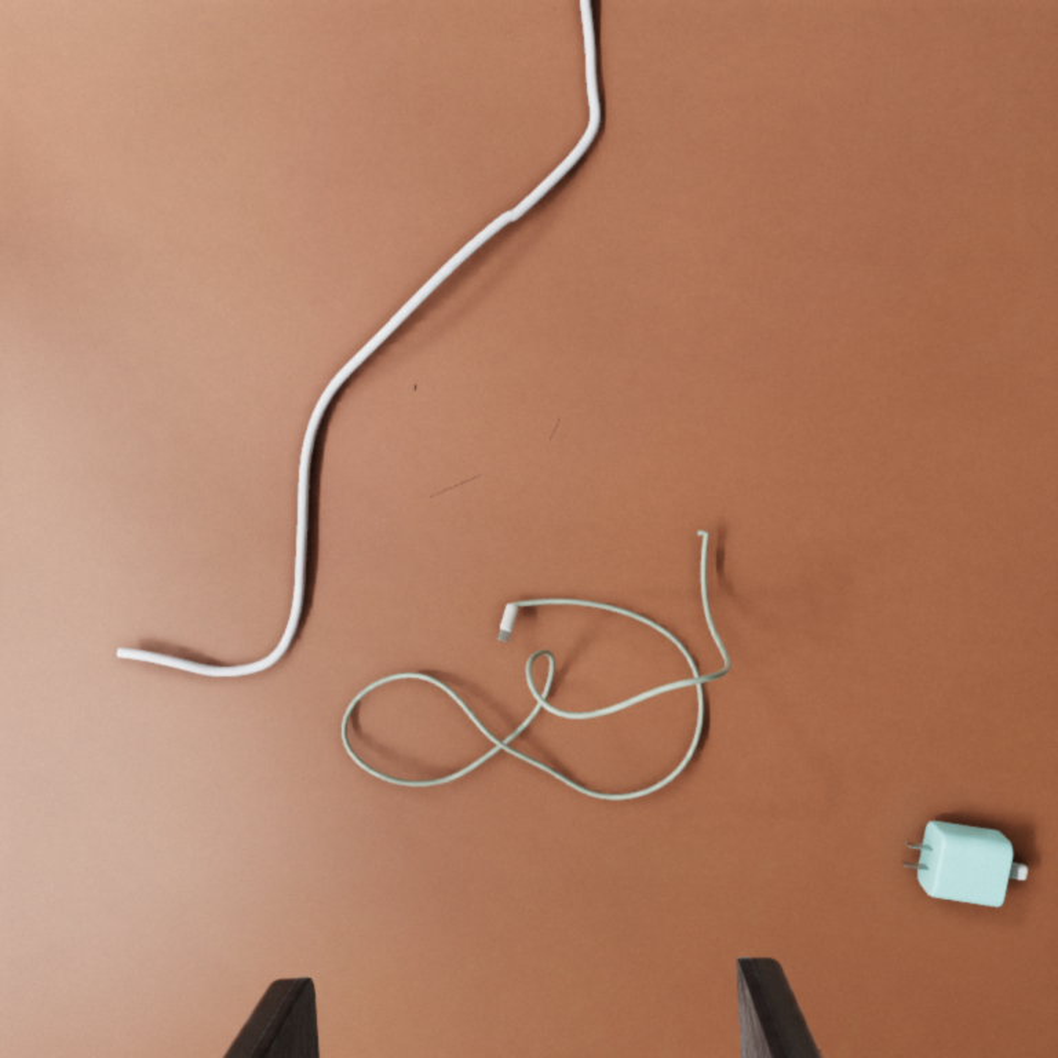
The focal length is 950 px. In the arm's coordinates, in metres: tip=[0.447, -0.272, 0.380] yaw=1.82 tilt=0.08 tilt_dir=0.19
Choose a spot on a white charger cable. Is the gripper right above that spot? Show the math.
White charger cable: pixel (697, 681)
Going straight down, the gripper lands at: (565, 573)
Offset right in the image ≈ 0.066 m
Offset up in the image ≈ -0.040 m
Image right, in the arm's axes = (cos(yaw), sin(yaw)) = (cos(1.82), sin(1.82)) = (-0.247, 0.969)
Image up, in the arm's axes = (-sin(yaw), cos(yaw)) = (-0.969, -0.247)
Move = offset right × image right + offset up × image up = 0.066 × (-0.247, 0.969) + (-0.040) × (-0.969, -0.247) = (0.022, 0.074) m
Goal = tip + move = (0.447, -0.272) + (0.022, 0.074) = (0.469, -0.198) m
Distance to move = √(0.022² + 0.074²) = 0.077 m
Lined up (within 0.02 m)? 0.077 ≥ 0.02, so no
